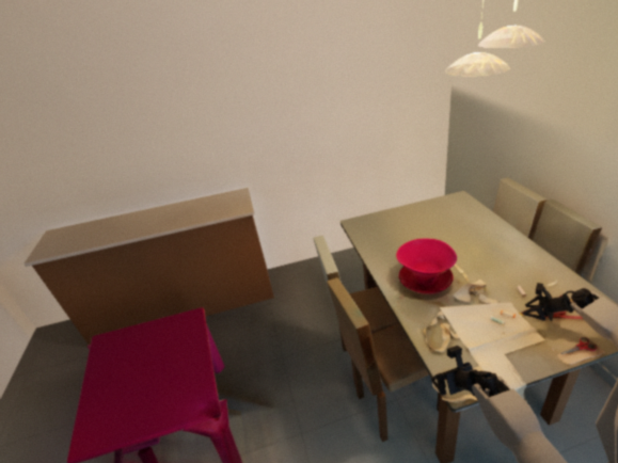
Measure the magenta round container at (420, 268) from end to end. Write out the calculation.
Real span: about 22.7 cm
Edge pixels: (403, 266), (452, 266)
Apparent span = 452 - 403 = 49 px
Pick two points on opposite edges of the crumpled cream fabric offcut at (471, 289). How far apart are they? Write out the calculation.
Real span: about 15.4 cm
Edge pixels: (456, 299), (485, 282)
Apparent span = sqrt((485 - 456)^2 + (299 - 282)^2) = 34 px
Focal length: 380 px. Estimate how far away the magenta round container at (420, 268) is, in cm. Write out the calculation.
Distance = focal length * real span / apparent span = 380 * 22.7 / 49 = 176.0 cm
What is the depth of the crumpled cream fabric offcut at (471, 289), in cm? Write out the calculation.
Distance = focal length * real span / apparent span = 380 * 15.4 / 34 = 172.1 cm
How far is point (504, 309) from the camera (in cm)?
166.5
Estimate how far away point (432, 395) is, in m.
2.265
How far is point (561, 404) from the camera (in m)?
1.954
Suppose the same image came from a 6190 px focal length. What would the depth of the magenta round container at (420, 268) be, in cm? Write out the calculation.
Distance = focal length * real span / apparent span = 6190 * 22.7 / 49 = 2867.6 cm
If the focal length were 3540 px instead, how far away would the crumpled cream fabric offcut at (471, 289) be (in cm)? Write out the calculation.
Distance = focal length * real span / apparent span = 3540 * 15.4 / 34 = 1603.4 cm
